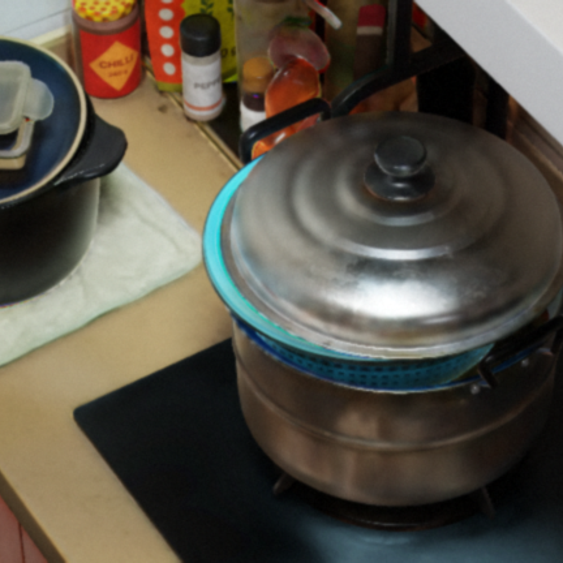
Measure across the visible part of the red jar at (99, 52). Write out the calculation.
Physical span ~ 6.5 cm
Edges: (74, 54), (140, 51)
Span in pixels = sqrt((140 - 74)**2 + (54 - 51)**2) = 66 px
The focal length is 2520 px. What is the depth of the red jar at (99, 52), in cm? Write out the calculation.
Distance = focal length * physical span / span in pixels = 2520 * 6.5 / 66 = 248.2 cm
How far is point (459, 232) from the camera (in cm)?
195.4
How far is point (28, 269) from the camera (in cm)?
226.7
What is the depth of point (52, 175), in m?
2.23
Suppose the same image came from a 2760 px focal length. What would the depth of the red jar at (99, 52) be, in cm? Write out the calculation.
Distance = focal length * physical span / span in pixels = 2760 * 6.5 / 66 = 271.8 cm
